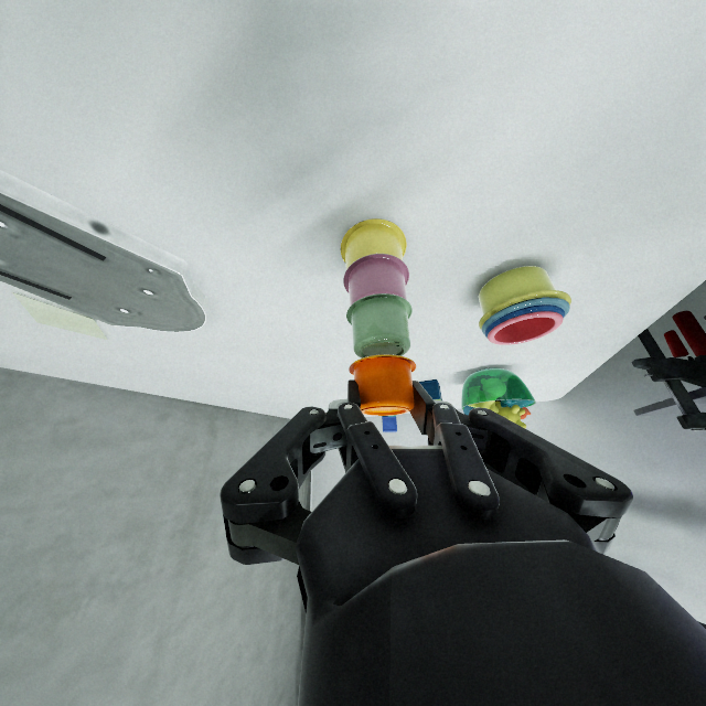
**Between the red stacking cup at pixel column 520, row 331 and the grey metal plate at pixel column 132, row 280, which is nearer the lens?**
The grey metal plate

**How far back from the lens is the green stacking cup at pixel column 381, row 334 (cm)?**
16 centimetres

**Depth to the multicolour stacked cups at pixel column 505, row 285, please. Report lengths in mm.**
244 millimetres

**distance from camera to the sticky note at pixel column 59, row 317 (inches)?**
13 inches

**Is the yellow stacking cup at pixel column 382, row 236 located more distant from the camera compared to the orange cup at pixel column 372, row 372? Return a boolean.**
True

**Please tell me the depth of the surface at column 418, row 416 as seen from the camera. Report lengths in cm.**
14 centimetres

